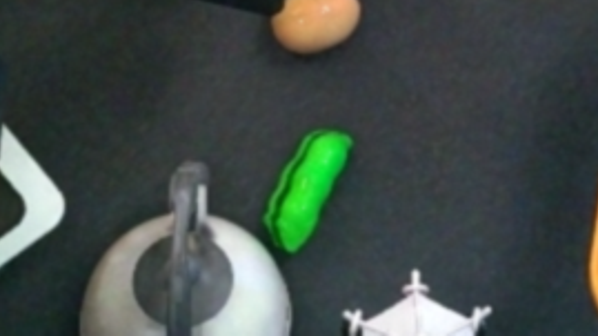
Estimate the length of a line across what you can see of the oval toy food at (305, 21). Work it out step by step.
Actual span ≈ 6.0 cm
Opposite edges: (273, 32), (360, 4)
Apparent span = √((360 − 273)² + (32 − 4)²) = 91 px
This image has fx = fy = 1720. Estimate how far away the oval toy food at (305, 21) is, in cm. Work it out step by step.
Depth = focal length × actual span ÷ apparent span = 1720 × 6.0 ÷ 91 = 113.4 cm
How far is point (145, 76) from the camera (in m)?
1.121
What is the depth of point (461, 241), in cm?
108.5
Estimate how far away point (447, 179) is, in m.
1.105
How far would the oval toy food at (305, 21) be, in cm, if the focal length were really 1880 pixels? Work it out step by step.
Depth = focal length × actual span ÷ apparent span = 1880 × 6.0 ÷ 91 = 124.0 cm
